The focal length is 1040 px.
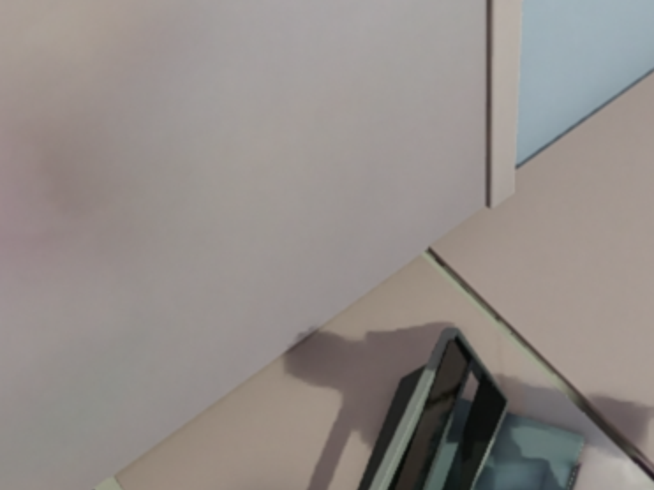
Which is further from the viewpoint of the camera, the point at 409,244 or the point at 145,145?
the point at 409,244

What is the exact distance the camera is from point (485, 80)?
117.0cm

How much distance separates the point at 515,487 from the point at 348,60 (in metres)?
0.500

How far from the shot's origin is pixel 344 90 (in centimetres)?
102.2

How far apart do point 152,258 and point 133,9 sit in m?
0.287

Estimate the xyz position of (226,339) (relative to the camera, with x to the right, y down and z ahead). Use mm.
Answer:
(-116, 108, 1190)

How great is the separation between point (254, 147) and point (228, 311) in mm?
235

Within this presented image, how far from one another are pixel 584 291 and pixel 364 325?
0.862 feet

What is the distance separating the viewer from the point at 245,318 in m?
1.185

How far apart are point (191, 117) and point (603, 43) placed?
25.29 inches

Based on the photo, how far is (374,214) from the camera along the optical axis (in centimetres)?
121.1

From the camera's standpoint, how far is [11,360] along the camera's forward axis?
0.966 metres

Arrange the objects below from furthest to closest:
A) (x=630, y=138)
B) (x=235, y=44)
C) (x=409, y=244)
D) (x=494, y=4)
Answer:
(x=630, y=138), (x=409, y=244), (x=494, y=4), (x=235, y=44)

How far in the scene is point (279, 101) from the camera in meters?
0.969

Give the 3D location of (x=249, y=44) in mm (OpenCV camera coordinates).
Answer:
(-67, -169, 895)

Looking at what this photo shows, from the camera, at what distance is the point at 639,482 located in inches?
45.33

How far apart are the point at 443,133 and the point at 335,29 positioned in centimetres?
27.2

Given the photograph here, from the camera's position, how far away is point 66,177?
855mm

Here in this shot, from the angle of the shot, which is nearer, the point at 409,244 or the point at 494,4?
the point at 494,4

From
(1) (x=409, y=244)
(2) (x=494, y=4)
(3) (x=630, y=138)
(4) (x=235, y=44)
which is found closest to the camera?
(4) (x=235, y=44)

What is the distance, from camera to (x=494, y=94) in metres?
1.181

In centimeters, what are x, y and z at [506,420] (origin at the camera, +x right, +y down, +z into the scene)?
(20.2, 19.9, 119.7)
